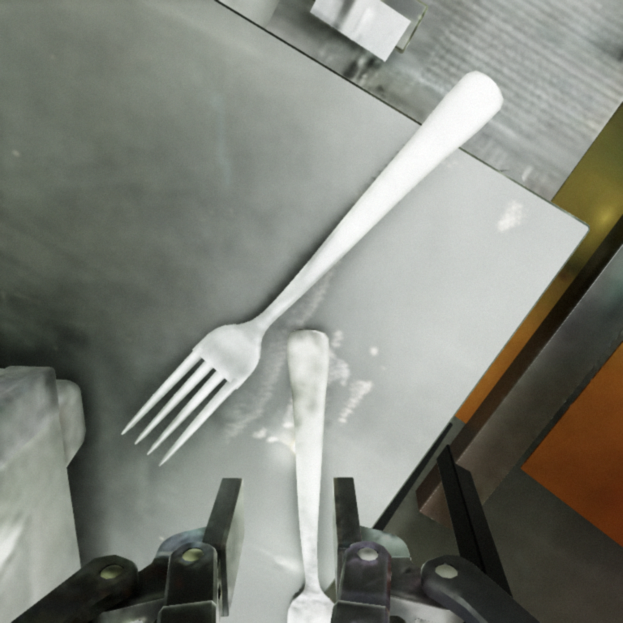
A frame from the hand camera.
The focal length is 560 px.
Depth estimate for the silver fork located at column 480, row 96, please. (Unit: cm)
approx. 19.4 cm
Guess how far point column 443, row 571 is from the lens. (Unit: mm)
approx. 132 mm
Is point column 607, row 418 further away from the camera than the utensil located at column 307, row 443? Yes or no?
yes
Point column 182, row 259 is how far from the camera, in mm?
approx. 223 mm
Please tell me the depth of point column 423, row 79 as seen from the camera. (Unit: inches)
approx. 34.8 in
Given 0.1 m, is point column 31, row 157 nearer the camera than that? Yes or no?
no
